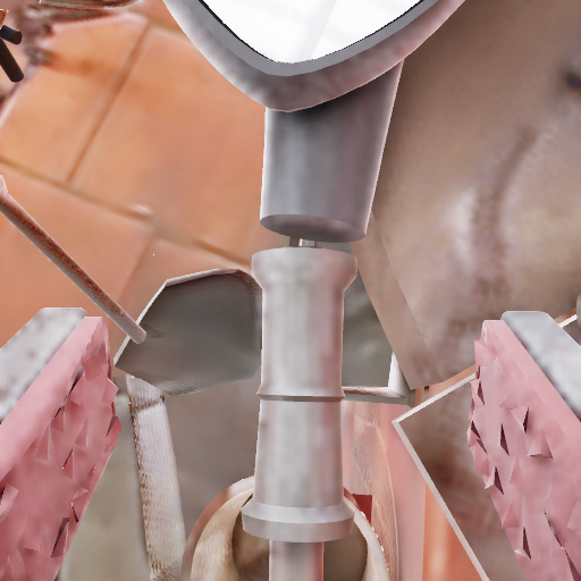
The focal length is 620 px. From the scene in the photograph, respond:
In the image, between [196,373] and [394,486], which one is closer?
[394,486]

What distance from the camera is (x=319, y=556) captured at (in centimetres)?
10.5

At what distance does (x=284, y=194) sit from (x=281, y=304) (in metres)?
0.019

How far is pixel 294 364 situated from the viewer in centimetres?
10.5

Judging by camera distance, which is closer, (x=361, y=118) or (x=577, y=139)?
(x=361, y=118)

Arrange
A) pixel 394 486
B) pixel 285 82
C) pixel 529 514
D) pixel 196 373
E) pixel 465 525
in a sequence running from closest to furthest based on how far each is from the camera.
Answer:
1. pixel 529 514
2. pixel 285 82
3. pixel 465 525
4. pixel 394 486
5. pixel 196 373

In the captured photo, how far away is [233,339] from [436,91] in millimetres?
432

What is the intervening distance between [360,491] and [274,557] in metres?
0.473

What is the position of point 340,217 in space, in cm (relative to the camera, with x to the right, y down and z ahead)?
(0.9, -1.2, 10.4)

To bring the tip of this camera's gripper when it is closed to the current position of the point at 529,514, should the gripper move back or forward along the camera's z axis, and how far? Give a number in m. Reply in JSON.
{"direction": "back", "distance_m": 0.019}

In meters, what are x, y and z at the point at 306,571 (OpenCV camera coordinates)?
(0.003, 0.047, 0.103)

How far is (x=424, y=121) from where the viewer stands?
133mm

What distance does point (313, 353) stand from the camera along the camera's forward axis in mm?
105

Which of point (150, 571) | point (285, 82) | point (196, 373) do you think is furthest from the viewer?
point (196, 373)

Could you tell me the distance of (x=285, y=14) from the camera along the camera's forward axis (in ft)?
0.320

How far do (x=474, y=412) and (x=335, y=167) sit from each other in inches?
1.97

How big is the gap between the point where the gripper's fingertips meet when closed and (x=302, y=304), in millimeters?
34

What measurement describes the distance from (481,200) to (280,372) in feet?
0.192

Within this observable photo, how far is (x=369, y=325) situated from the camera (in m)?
0.351

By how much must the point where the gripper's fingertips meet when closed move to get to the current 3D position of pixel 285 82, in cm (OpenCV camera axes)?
(-0.1, -4.2, 2.1)

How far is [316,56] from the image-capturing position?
0.097m

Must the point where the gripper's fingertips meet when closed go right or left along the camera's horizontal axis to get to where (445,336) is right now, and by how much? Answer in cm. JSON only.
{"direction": "right", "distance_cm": 3.1}

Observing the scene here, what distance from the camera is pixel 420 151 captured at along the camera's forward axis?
132 millimetres

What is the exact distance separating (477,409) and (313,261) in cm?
4.3

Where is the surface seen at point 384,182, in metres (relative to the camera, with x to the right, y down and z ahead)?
(0.020, -0.023, 0.130)

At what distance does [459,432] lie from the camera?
0.125 meters

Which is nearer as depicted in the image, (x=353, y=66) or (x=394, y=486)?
(x=353, y=66)
